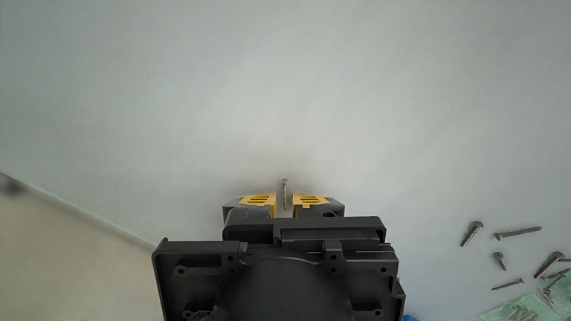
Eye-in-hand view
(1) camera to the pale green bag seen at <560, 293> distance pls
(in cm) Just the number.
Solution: 26.9
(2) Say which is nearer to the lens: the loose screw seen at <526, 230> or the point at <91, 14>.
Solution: point at <91, 14>
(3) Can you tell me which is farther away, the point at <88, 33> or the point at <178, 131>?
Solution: point at <178, 131>
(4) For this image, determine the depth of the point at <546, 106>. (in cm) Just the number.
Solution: 17.3
